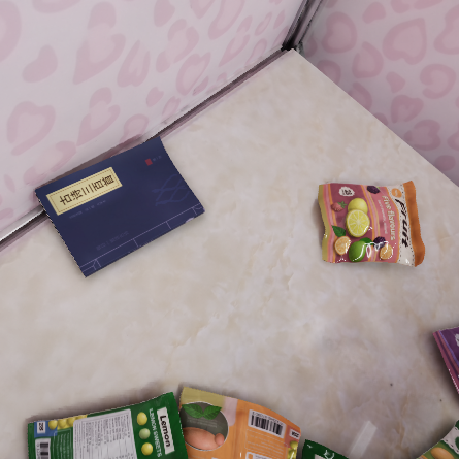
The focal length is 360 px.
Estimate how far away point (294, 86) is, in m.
0.65
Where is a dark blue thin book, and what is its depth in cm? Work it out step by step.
Pixel: (98, 199)
Edge pixels: (58, 234), (177, 169)
Size in the image = sqrt((177 - 58)^2 + (234 - 169)^2) = 136 px
Actual size: about 18.3 cm
Distance from the camera = focal length * actual size / size in the image = 360 * 18.3 / 136 = 48.4 cm
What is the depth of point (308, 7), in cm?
64.2
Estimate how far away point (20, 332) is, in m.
0.41
